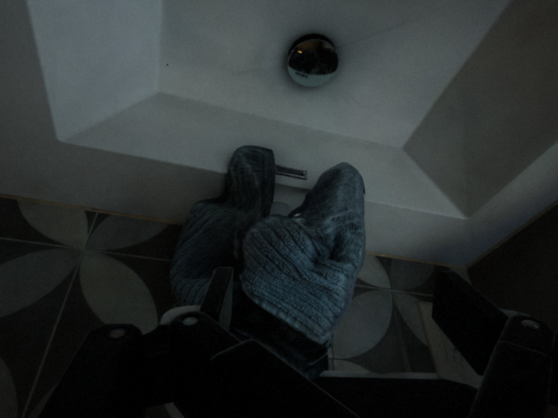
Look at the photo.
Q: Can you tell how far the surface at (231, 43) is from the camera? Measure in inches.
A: Close to 18.4 inches.
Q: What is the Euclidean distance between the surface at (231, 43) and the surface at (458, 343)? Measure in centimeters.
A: Best guess: 43.7 centimeters.
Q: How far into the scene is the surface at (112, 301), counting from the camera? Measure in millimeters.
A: Maybe 457 millimeters.
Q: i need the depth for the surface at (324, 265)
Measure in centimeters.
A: The depth is 32.4 centimeters.
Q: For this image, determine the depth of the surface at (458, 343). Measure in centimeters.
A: Its depth is about 13.6 centimeters.
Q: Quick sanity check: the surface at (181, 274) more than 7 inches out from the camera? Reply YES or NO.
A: YES
